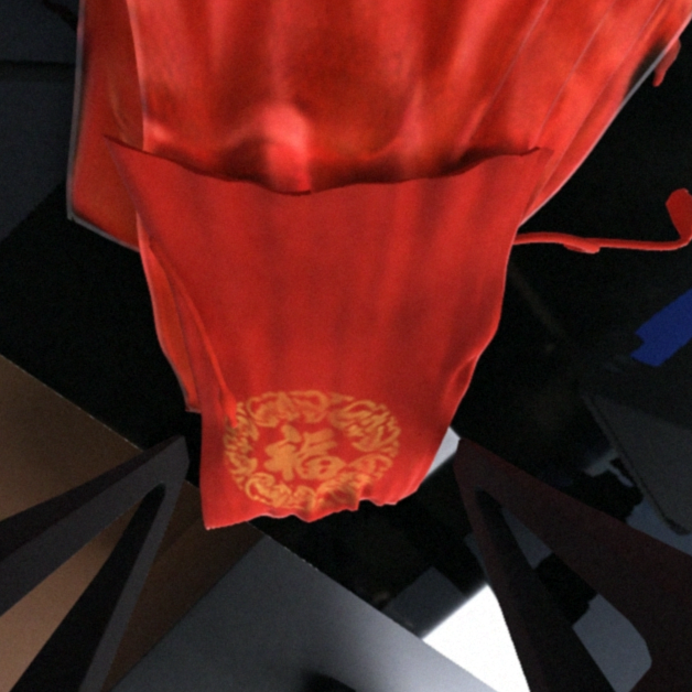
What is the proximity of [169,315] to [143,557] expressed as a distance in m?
0.069

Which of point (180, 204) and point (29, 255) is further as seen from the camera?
point (29, 255)

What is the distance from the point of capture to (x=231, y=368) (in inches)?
3.23

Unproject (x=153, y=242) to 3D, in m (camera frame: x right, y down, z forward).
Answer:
(-0.041, -0.022, 0.056)

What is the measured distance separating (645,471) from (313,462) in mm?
176

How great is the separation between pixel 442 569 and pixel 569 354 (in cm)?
12.2

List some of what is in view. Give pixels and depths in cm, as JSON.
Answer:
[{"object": "red drawstring pouch", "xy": [375, 305], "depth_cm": 7.0}]

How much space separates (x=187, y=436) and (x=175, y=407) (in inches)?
0.53

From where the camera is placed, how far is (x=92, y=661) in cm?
6.6

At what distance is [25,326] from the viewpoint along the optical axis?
93 mm

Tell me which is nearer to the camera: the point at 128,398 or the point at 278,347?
the point at 278,347

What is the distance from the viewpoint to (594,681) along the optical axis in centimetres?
7.3

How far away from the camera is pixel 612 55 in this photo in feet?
0.179

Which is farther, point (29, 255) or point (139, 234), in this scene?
point (29, 255)

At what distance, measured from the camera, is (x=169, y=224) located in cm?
5.3

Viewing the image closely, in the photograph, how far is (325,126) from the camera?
4.7cm

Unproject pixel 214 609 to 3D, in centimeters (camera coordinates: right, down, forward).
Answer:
(-17.0, 32.9, 37.3)

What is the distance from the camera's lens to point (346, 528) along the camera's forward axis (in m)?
0.138
